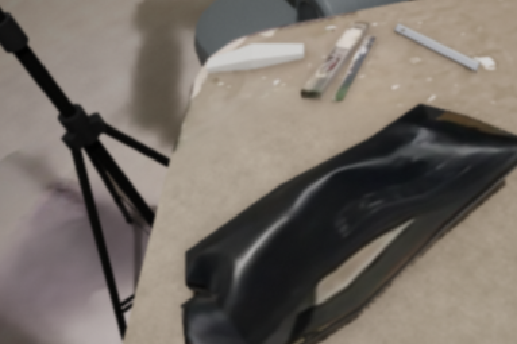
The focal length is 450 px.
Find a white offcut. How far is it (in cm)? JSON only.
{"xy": [239, 58], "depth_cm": 40.0}
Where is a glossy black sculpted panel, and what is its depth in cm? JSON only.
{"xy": [290, 288], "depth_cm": 24.5}
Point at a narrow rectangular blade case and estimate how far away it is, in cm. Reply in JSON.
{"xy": [342, 57], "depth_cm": 36.9}
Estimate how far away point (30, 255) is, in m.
1.121
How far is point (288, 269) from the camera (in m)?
0.253
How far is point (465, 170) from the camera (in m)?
0.250
